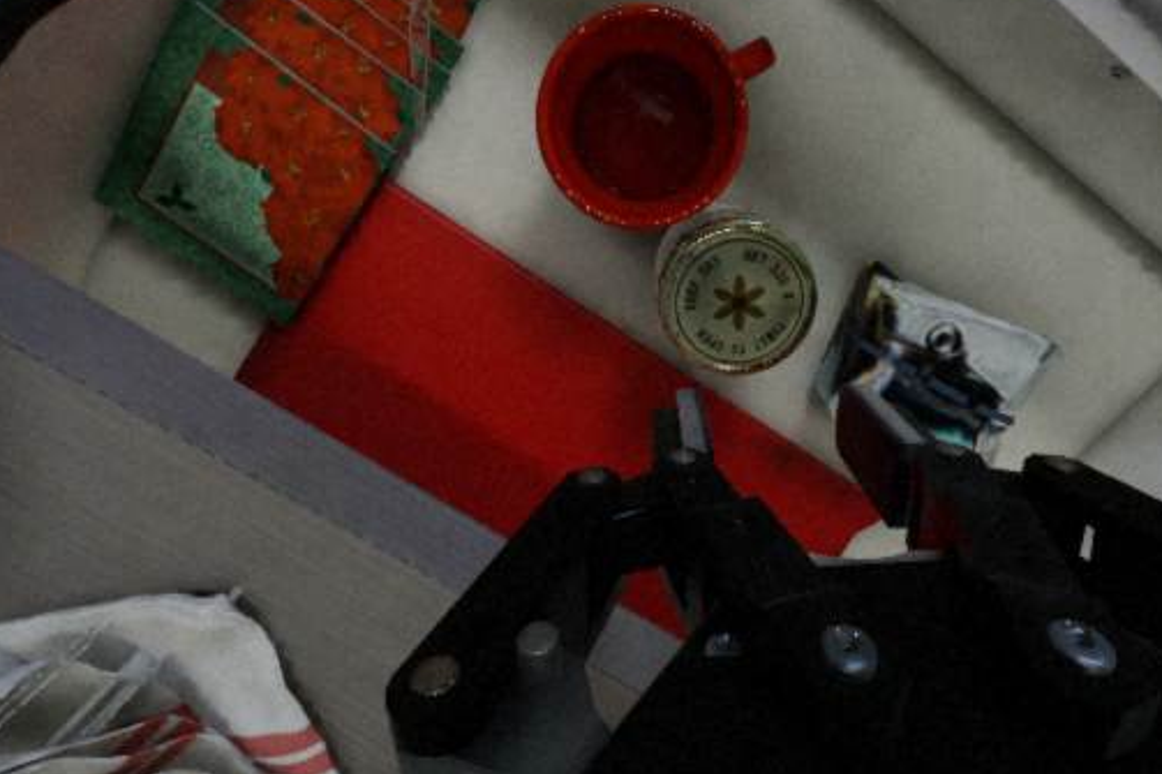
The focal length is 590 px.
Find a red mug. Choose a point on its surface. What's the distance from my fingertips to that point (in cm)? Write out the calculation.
Where the fingertips would meet: at (767, 418), depth ~ 16.9 cm
Red mug: at (611, 125), depth ~ 32.9 cm
Forward = object depth - fingertip depth = 32.9 - 16.9 = 16.0 cm
Right of the fingertips ~ -5.2 cm
Down from the fingertips ~ -14.0 cm
Total distance = sqrt(forward**2 + right**2 + down**2) = sqrt(16.0**2 + (-5.2)**2 + (-14.0)**2) = 21.9 cm
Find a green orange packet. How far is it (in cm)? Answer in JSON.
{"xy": [329, 88], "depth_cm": 31.5}
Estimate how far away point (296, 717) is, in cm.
22.1
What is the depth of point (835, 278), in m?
0.36
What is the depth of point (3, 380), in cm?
18.8
